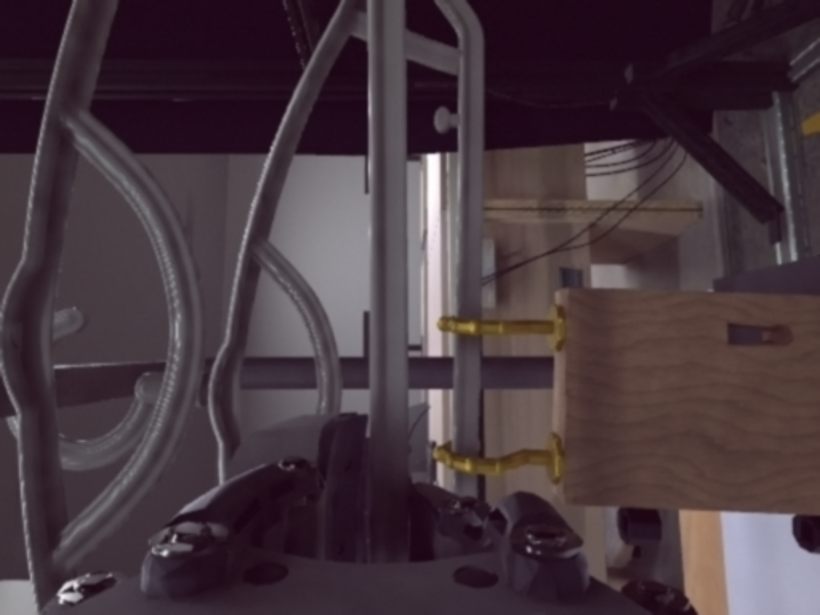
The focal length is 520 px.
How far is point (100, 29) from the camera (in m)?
0.14
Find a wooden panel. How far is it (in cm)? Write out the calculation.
Pixel: (657, 370)
Edge pixels: (685, 509), (691, 291)
Apparent size = sqrt((691 - 685)^2 + (509 - 291)^2) = 218 px
Actual size: about 8.2 cm
Distance from the camera = focal length * actual size / apparent size = 520 * 8.2 / 218 = 19.6 cm
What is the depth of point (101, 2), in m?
0.14
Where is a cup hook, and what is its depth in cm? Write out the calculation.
Pixel: (529, 457)
Edge pixels: (434, 458), (563, 458)
Apparent size = 563 - 434 = 129 px
Actual size: about 4.9 cm
Distance from the camera = focal length * actual size / apparent size = 520 * 4.9 / 129 = 19.8 cm
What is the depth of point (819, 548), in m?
0.20
